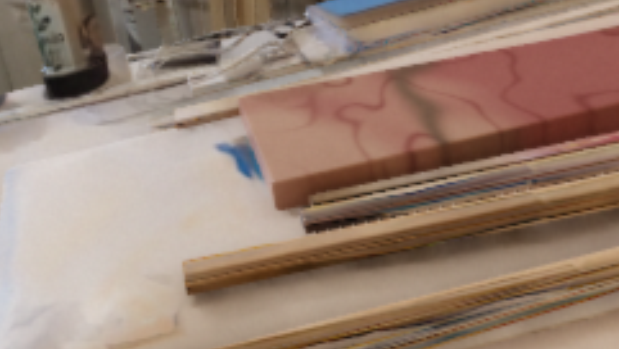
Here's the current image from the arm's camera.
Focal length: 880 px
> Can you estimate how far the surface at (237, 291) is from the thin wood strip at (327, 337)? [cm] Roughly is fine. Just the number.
6
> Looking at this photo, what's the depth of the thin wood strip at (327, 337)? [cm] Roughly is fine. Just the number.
42
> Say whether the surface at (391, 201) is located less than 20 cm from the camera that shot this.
No.
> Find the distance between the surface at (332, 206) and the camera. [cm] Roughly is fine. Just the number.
51
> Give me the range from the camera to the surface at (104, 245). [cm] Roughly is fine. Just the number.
54
